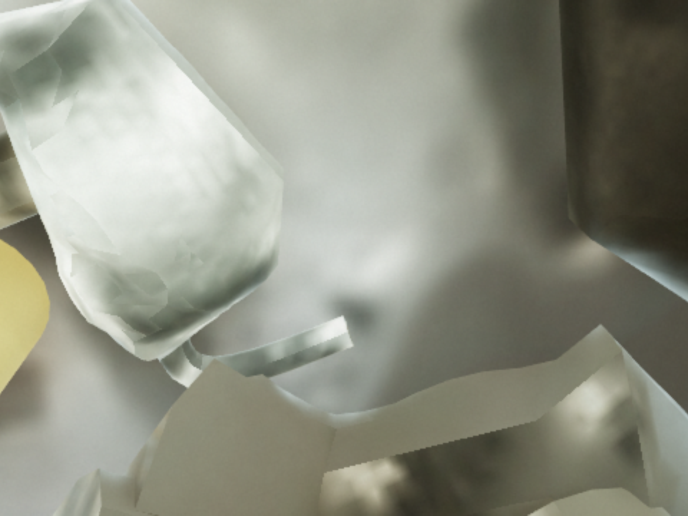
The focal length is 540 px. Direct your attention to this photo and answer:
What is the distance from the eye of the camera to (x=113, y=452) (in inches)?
4.05

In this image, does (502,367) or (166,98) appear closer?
(166,98)

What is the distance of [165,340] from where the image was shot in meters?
0.06

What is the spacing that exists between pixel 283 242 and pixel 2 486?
0.07 m

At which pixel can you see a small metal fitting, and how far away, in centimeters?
(182, 232), 5.5 centimeters

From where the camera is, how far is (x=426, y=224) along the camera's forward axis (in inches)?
3.69

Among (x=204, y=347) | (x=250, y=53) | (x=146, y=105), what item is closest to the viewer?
(x=146, y=105)

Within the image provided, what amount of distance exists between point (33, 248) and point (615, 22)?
8.2cm

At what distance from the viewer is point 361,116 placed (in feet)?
0.27

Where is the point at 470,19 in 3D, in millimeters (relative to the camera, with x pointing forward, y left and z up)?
(80, -19, 35)

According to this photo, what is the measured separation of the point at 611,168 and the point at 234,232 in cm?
4.2

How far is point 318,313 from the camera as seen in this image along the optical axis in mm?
98

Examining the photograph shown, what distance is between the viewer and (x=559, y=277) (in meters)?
0.10

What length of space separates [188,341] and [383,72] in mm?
48

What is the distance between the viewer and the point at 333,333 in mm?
80

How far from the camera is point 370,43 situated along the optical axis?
0.08 m

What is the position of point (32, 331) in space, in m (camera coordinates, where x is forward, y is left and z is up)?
(0.082, 0.047, -0.011)

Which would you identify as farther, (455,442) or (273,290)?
(273,290)
